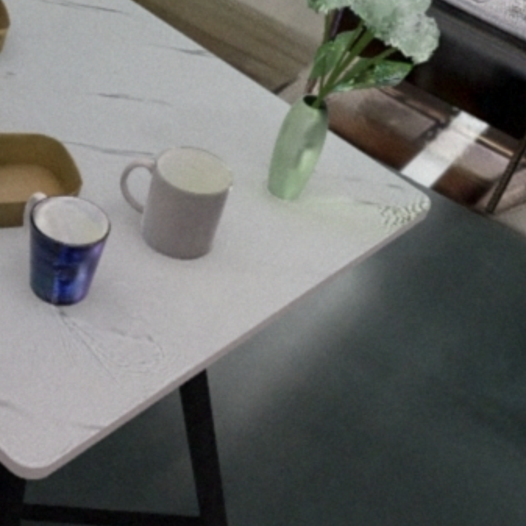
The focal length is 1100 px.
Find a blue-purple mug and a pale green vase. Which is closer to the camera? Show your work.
Blue-purple mug: pixel (78, 225), depth ≈ 110.2 cm
Pale green vase: pixel (291, 147), depth ≈ 126.1 cm
Depths: 110.2 < 126.1
Closer to the camera: blue-purple mug
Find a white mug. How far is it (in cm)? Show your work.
Pixel: (205, 181)
Edges: (155, 251), (186, 146)
Apparent span = √((186 − 155)² + (251 − 146)²) = 109 px
True span ≈ 11.8 cm
Depth = focal length × true span / apparent span = 1100 × 11.8 / 109 = 119.1 cm
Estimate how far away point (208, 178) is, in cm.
120.7
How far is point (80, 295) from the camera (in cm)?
109.9
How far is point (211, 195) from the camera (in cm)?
113.9
